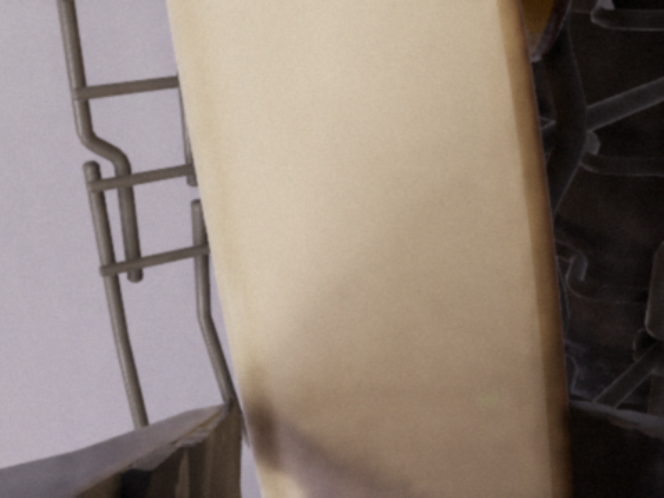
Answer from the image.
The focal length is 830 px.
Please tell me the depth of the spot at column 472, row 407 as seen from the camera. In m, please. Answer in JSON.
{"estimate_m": 0.066}

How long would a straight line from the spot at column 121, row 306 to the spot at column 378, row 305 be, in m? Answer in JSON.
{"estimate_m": 0.221}

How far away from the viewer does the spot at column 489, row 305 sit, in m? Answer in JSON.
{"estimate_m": 0.062}

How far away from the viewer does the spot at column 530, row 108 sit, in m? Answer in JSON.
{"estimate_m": 0.059}

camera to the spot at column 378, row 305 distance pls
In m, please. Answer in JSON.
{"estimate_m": 0.071}

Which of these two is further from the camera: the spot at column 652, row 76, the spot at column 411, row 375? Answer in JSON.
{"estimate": "spot at column 652, row 76"}

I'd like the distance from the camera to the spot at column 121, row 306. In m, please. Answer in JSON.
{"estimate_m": 0.278}

